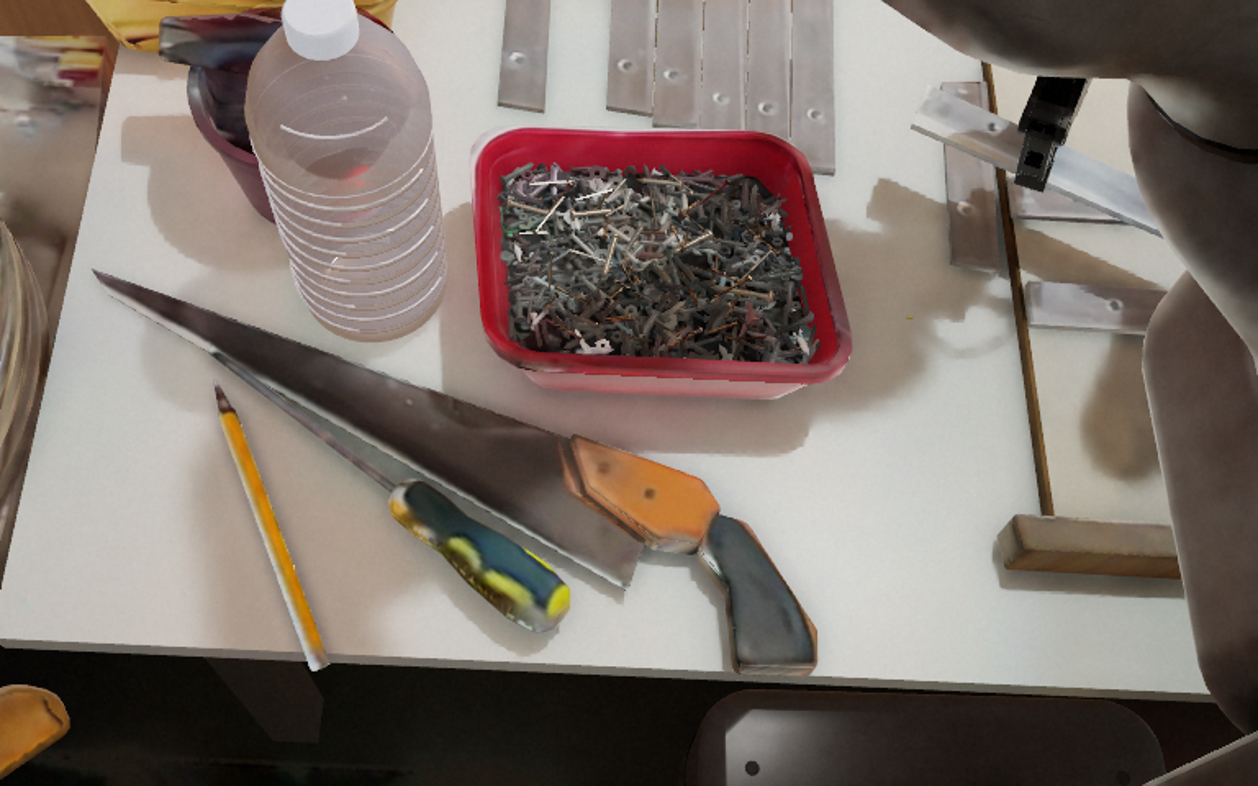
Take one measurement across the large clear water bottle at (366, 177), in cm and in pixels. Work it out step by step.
Real size ≈ 8.7 cm
Edges: (267, 194), (437, 166)
Size in the image = √((437 − 267)² + (194 − 166)²) = 172 px
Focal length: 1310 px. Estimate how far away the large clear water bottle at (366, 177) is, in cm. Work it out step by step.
Distance = focal length × real size / size in the image = 1310 × 8.7 / 172 = 66.3 cm
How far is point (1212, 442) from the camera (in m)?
0.43
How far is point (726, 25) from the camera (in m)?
0.90
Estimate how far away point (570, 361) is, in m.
0.70
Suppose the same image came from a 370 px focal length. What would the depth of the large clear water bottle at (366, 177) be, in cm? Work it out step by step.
Distance = focal length × real size / size in the image = 370 × 8.7 / 172 = 18.7 cm
